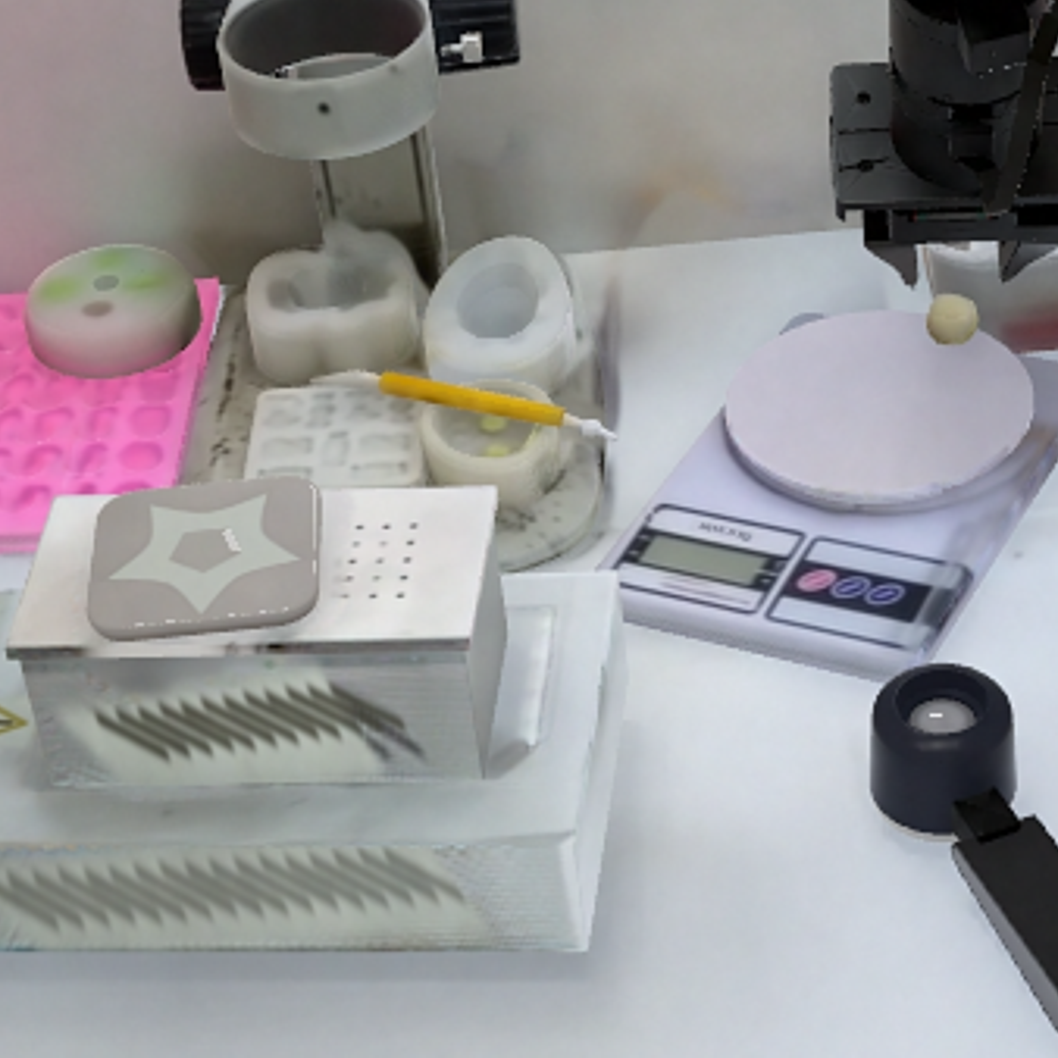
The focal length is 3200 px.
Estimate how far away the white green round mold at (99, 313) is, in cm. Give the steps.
Physical span ≈ 7.6 cm
Edge pixels: (25, 328), (198, 294)
Span in pixels = √((198 - 25)² + (328 - 294)²) = 176 px
Depth = focal length × physical span / span in pixels = 3200 × 7.6 / 176 = 138.2 cm
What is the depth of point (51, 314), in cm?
138.2
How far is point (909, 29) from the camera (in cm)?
112.6
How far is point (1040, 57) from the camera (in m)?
1.104
